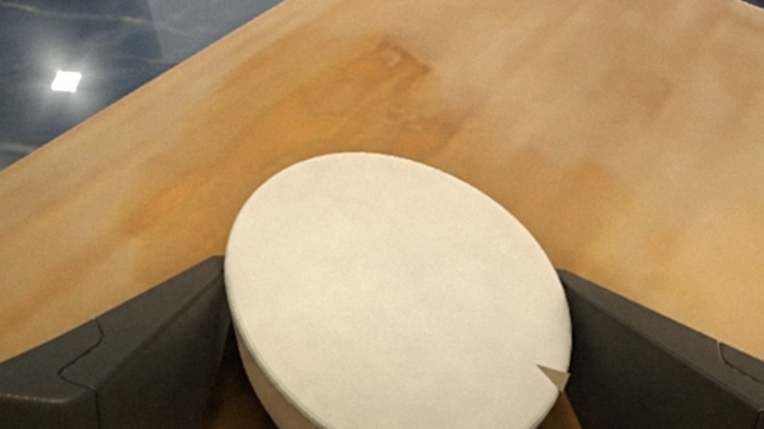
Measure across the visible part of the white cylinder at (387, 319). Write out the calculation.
Real size ≈ 5.9 cm
Edge pixels: (279, 428), (501, 207)
Size in pixels = √((501 - 279)² + (428 - 207)²) = 313 px
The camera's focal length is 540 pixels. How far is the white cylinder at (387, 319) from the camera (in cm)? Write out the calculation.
Distance from the camera = focal length × real size / size in pixels = 540 × 5.9 / 313 = 10.2 cm
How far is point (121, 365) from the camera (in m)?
0.062
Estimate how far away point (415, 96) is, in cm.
15.6
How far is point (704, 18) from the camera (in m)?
0.188
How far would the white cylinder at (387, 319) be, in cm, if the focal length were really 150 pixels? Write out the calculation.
Distance from the camera = focal length × real size / size in pixels = 150 × 5.9 / 313 = 2.8 cm
